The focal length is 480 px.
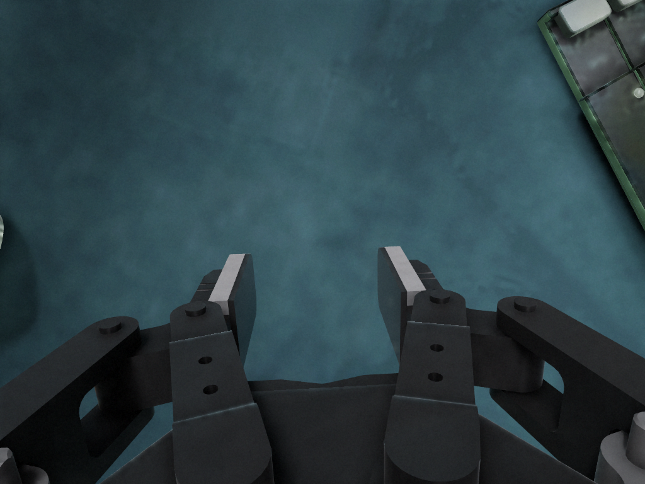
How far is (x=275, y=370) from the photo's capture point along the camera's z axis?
26.6cm

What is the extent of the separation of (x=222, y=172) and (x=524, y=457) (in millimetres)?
224

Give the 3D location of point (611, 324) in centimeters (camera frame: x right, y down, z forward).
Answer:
(15.9, 4.6, 26.6)

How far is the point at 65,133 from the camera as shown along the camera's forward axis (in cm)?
26.5

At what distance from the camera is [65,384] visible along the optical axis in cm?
8.9

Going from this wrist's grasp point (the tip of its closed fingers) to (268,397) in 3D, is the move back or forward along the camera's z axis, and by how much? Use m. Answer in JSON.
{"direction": "back", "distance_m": 0.071}

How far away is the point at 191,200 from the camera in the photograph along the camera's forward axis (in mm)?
265

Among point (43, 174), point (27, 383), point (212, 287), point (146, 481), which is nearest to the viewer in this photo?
point (146, 481)

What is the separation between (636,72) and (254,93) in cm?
20.2

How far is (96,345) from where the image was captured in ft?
0.34

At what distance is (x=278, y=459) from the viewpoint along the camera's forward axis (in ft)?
0.23

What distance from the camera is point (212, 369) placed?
3.28 inches

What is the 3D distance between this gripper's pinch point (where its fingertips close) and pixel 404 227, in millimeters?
121

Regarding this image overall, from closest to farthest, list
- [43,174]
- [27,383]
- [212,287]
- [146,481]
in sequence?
[146,481], [27,383], [212,287], [43,174]

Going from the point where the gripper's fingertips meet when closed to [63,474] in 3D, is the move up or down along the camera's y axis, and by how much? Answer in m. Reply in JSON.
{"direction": "down", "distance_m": 0.029}

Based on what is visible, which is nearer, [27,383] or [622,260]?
[27,383]

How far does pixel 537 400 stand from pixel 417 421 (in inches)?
2.28

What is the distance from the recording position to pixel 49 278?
265mm

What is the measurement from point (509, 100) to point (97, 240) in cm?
23.9

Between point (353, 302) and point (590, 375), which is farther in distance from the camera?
point (353, 302)

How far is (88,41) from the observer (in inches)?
10.44

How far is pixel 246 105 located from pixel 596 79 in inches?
7.44

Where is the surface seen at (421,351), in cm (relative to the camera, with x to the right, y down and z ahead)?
(1.8, 2.0, 8.6)

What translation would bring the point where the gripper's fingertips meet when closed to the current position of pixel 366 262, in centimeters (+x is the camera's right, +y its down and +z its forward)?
(2.6, -0.2, 10.9)

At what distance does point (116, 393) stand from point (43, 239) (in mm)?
193

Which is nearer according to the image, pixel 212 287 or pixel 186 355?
pixel 186 355

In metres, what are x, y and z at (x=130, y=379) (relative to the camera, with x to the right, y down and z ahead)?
(-0.043, 0.031, 0.108)
